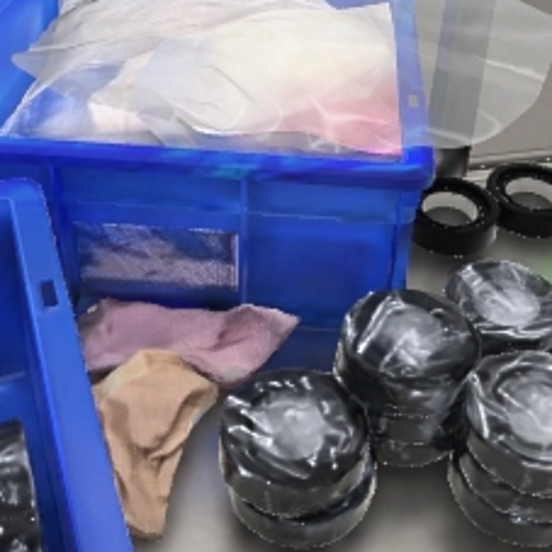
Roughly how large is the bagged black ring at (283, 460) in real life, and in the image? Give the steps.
Actual size ≈ 7.4 cm
Opposite edges: (219, 442), (369, 442)
Apparent size = 369 − 219 = 150 px
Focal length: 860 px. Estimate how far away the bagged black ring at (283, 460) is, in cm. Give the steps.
Distance = focal length × actual size / apparent size = 860 × 7.4 / 150 = 42.4 cm
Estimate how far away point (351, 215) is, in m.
0.487
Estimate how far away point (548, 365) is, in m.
0.445
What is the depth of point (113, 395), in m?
0.451
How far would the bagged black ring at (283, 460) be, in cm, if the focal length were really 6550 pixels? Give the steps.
Distance = focal length × actual size / apparent size = 6550 × 7.4 / 150 = 323.1 cm
